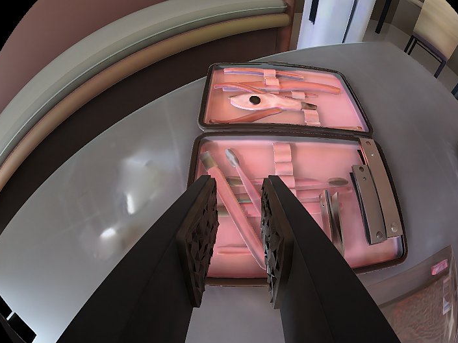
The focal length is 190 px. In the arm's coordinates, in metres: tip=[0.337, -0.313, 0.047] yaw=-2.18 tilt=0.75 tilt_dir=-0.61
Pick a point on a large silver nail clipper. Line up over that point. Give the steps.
Large silver nail clipper: at (390, 215)
Spot straight below the gripper: (240, 221)
Error right in the picture: about 0.099 m
Error up in the picture: about -0.003 m
Picture right, in the arm's axes = (cos(yaw), sin(yaw)) = (cos(-2.18), sin(-2.18)) = (-0.572, -0.820)
Picture up, in the arm's axes = (-sin(yaw), cos(yaw)) = (0.820, -0.572)
Move = error right * picture right + error up * picture up = 0.099 * (-0.572, -0.820) + (-0.003) * (0.820, -0.572) = (-0.059, -0.079) m
New position = tip + move = (0.337, -0.313) + (-0.059, -0.079) = (0.278, -0.392) m
Distance to move = sqrt((-0.059)^2 + (-0.079)^2) = 0.099 m
Lined up before moving (within 0.02 m)? 0.099 >= 0.02, so no
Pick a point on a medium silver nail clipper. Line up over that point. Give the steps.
Medium silver nail clipper: at (366, 203)
Spot straight below the gripper: (240, 221)
Error right in the picture: about 0.083 m
Error up in the picture: about 0.008 m
Picture right, in the arm's axes = (cos(yaw), sin(yaw)) = (cos(-2.18), sin(-2.18)) = (-0.572, -0.820)
Picture up, in the arm's axes = (-sin(yaw), cos(yaw)) = (0.820, -0.572)
Move = error right * picture right + error up * picture up = 0.083 * (-0.572, -0.820) + 0.008 * (0.820, -0.572) = (-0.041, -0.073) m
New position = tip + move = (0.337, -0.313) + (-0.041, -0.073) = (0.296, -0.386) m
Distance to move = sqrt((-0.041)^2 + (-0.073)^2) = 0.084 m
Lined up before moving (within 0.02 m)? 0.084 >= 0.02, so no
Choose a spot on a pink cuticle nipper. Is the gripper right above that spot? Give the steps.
Pink cuticle nipper: at (254, 98)
Spot straight below the gripper: (240, 221)
Error right in the picture: about 0.011 m
Error up in the picture: about 0.101 m
Picture right, in the arm's axes = (cos(yaw), sin(yaw)) = (cos(-2.18), sin(-2.18)) = (-0.572, -0.820)
Picture up, in the arm's axes = (-sin(yaw), cos(yaw)) = (0.820, -0.572)
Move = error right * picture right + error up * picture up = 0.011 * (-0.572, -0.820) + 0.101 * (0.820, -0.572) = (0.077, -0.067) m
New position = tip + move = (0.337, -0.313) + (0.077, -0.067) = (0.414, -0.380) m
Distance to move = sqrt(0.077^2 + (-0.067)^2) = 0.102 m
Lined up (within 0.02 m)? 0.102 >= 0.02, so no
